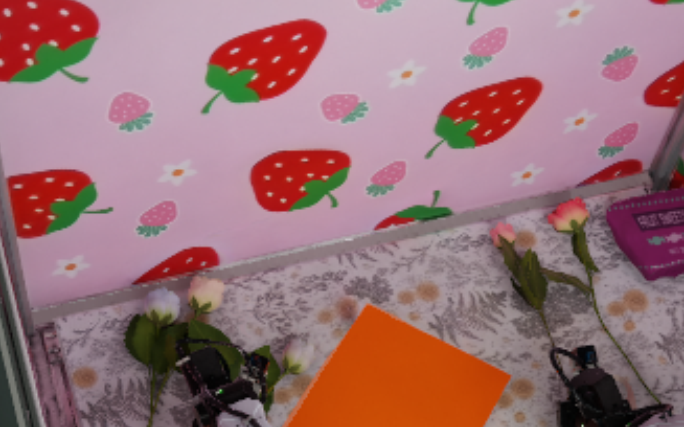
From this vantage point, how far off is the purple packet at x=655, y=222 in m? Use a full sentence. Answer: The distance between the lens and the purple packet at x=655, y=222 is 2.58m.
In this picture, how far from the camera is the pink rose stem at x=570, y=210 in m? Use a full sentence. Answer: The estimated depth of the pink rose stem at x=570, y=210 from the camera is 2.57m.
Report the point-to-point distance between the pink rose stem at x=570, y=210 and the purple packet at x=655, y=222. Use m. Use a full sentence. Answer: The actual distance between the pink rose stem at x=570, y=210 and the purple packet at x=655, y=222 is close to 0.15m.
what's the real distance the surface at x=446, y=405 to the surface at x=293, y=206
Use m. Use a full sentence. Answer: The straight-line distance between the surface at x=446, y=405 and the surface at x=293, y=206 is 0.42m.
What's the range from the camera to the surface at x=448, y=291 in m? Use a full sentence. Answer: In this image, the depth of the surface at x=448, y=291 is roughly 2.52m.
